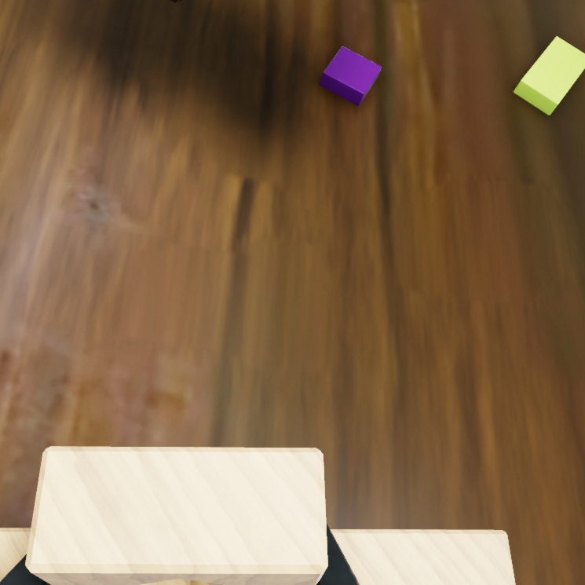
Tell me how far into the scene the lime rectangular block located at (550, 83) sits, measured from the camera. Give it in centimetres. Answer in a sentence.
The lime rectangular block located at (550, 83) sits about 44.9 centimeters away.
Does the lime rectangular block located at (550, 83) measure less than 4 centimeters from side to side? Answer yes or no.
Yes
Give your best guess for how wide the purple square block located at (352, 82) is. Give it in centimetres. Answer in a sentence.
My estimate is 2.9 centimeters.
